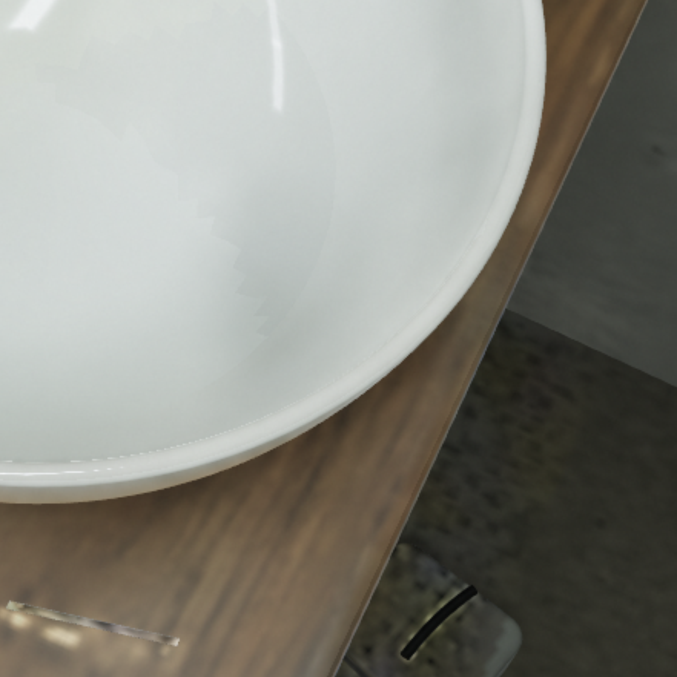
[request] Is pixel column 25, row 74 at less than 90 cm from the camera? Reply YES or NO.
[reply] YES
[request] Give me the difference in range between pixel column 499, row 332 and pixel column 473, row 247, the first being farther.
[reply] 104.3 cm
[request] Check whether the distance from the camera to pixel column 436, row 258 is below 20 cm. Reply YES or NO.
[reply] NO
